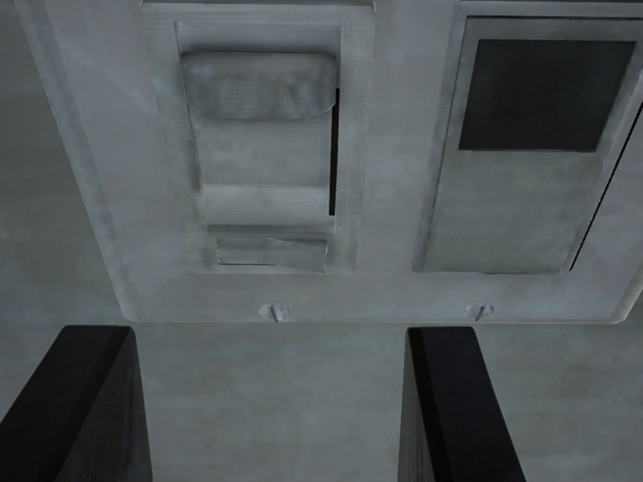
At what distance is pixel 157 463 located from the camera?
25.6 centimetres

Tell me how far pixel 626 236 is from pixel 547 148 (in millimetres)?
32

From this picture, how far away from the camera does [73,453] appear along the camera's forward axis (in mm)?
62

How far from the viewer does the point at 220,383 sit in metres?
0.213

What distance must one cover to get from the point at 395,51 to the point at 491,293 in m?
0.069

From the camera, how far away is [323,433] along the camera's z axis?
23.8 centimetres

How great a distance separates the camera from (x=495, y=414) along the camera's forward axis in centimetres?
6.5

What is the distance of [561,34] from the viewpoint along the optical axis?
0.118 meters

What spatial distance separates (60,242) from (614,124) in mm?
111

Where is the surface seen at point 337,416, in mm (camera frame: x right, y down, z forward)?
(5, 51, 229)

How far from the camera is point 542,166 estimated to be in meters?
0.139

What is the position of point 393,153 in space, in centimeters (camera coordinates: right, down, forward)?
(1.3, -1.5, 13.7)

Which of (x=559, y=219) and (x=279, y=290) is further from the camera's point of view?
(x=279, y=290)

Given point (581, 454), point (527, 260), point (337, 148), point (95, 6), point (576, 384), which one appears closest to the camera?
point (95, 6)

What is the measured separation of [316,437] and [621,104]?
5.82 inches

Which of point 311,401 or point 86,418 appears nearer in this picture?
point 86,418

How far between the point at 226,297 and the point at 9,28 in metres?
0.072

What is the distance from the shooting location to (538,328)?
0.631ft

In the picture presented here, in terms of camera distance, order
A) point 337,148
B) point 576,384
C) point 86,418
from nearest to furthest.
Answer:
point 86,418 < point 337,148 < point 576,384

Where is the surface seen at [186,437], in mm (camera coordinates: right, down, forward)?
(-41, 60, 240)

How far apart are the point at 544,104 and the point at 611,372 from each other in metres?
0.107

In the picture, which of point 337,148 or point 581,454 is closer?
point 337,148

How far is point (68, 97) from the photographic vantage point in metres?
0.128
